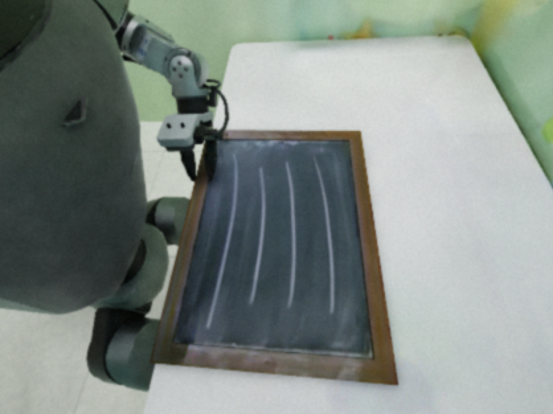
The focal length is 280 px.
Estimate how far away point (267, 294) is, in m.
0.386
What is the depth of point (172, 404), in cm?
33.3
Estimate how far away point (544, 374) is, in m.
0.319
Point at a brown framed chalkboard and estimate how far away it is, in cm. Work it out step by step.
Position in the image: (274, 224)
Edges: (273, 374), (295, 131)
Span in the image = sqrt((295 - 273)**2 + (374 - 131)**2) = 244 px
Real span ~ 39.1 cm
Distance = focal length * real span / span in the image = 280 * 39.1 / 244 = 44.9 cm
